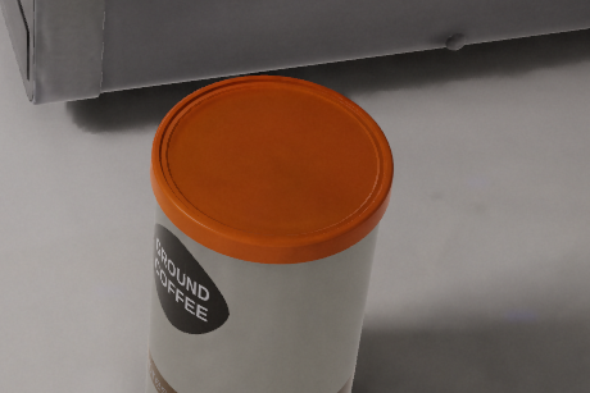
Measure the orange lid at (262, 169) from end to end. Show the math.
Actual size ~ 7.6 cm
Endpoints: (150, 169), (393, 169)
Apparent size = 393 - 150 = 243 px
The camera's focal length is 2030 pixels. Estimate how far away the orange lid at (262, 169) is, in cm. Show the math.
Distance from the camera = focal length * actual size / apparent size = 2030 * 7.6 / 243 = 63.5 cm
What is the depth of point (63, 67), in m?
0.790
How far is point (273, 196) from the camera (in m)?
0.623
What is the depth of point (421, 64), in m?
0.864
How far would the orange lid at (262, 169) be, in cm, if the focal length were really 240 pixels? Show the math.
Distance from the camera = focal length * actual size / apparent size = 240 * 7.6 / 243 = 7.5 cm
